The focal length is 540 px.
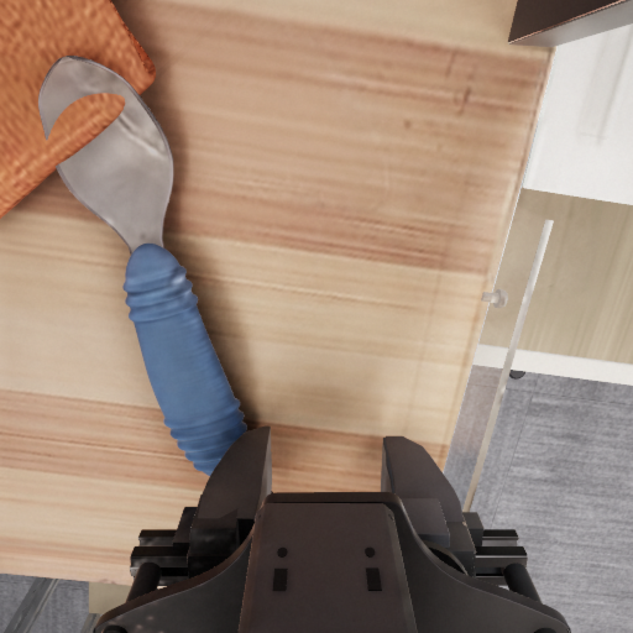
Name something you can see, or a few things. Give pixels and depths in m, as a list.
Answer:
- blue-handled spoon (162, 317): 0.149 m

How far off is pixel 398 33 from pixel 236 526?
12.9 cm

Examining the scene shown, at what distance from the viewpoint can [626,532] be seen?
949 millimetres

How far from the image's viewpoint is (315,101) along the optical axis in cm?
14.6

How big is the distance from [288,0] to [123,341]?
10.8 cm

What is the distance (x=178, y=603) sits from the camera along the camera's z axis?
11.2cm

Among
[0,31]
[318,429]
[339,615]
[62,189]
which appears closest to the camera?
[339,615]

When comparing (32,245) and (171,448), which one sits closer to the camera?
(32,245)

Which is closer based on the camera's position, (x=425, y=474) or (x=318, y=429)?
(x=425, y=474)

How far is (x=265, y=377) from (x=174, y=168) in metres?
0.069

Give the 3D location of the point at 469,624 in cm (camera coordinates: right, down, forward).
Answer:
(3.2, 6.5, 11.4)

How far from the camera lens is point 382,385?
6.90 inches

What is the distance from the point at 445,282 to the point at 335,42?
7.3 cm

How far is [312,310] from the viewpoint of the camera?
0.546 feet

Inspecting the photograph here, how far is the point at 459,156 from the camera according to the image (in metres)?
0.151

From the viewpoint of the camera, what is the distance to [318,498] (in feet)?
0.342

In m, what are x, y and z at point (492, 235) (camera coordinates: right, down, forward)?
(0.052, -0.024, 0.159)

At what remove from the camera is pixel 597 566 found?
97.5 centimetres
